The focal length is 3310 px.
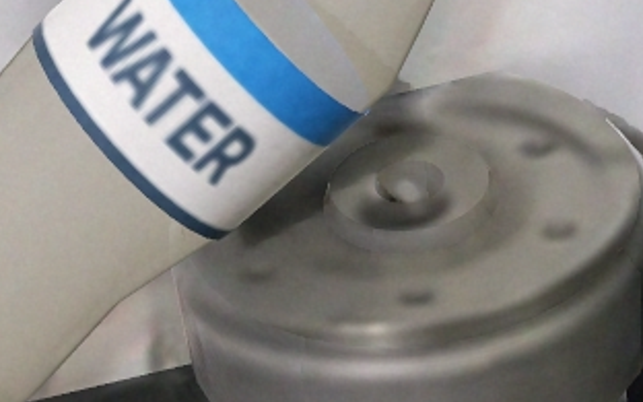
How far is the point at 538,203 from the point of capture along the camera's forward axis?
752 mm

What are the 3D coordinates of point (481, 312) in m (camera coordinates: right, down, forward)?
(0.035, 0.024, 0.724)

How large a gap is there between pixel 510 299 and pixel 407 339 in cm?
2.6

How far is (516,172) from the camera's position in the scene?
76.2cm

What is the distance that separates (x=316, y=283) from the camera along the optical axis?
2.411 ft

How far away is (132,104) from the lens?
703 mm

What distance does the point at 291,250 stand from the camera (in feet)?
2.44

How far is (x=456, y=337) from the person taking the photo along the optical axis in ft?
2.35

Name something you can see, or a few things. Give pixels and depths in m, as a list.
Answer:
- grey metal cylinder [520,215]: 0.749 m
- water bottle [244,46]: 0.697 m

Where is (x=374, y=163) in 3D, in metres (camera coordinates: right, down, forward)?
(0.012, -0.009, 0.760)

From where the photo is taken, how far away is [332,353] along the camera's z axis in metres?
0.72

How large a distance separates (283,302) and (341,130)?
41 mm

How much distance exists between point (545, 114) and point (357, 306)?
80 mm

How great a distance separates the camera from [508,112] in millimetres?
781
